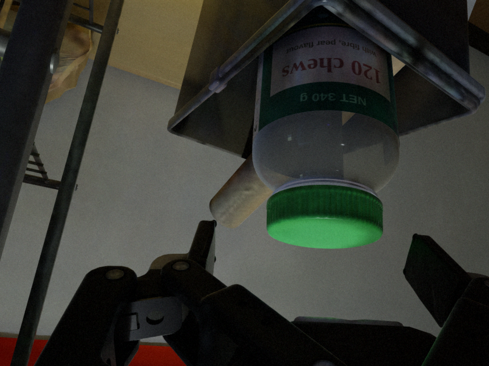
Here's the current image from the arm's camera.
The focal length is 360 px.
EE-frame vertical error pixel (224, 28): up 0.10 m
camera depth of pixel (325, 22): 0.19 m
Vertical direction from the gripper's centerline to pixel (88, 9) in wrist view: up
gripper-frame in-plane fingertip move to pixel (325, 22): right 0.01 m, up 0.10 m
pixel (88, 9) distance to camera: 0.39 m
pixel (224, 28) L/R of the fingertips: left
left or right from the jaws to pixel (88, 9): left
